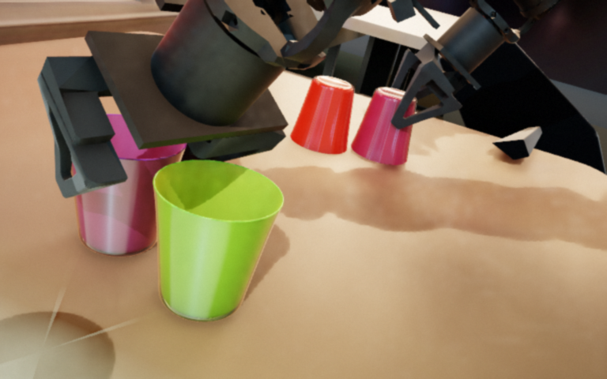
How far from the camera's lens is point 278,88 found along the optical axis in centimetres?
86.3

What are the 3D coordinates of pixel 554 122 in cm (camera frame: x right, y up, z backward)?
(48.8, 13.0, -97.4)

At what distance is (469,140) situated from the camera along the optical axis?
2.778ft

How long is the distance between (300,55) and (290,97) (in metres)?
0.623

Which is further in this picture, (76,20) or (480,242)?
(76,20)

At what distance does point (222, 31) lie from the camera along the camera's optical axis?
0.723ft

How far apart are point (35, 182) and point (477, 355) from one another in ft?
1.198

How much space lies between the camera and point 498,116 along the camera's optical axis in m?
1.001

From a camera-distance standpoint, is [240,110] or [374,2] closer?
[374,2]

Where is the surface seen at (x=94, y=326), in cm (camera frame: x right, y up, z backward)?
(-12.0, -7.9, -28.7)

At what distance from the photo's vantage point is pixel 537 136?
898 mm

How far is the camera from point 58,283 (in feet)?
1.020

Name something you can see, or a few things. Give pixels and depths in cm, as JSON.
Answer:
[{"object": "green cup", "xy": [219, 231], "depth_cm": 26.7}, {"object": "crimson cup", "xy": [369, 140], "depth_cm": 62.8}, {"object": "red cup", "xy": [329, 95], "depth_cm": 60.2}]

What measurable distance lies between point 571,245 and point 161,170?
45.6 cm

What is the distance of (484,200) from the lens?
1.993 ft

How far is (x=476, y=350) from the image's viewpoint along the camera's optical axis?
1.140ft

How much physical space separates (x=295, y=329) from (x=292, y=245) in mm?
102

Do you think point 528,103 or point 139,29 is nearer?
point 528,103
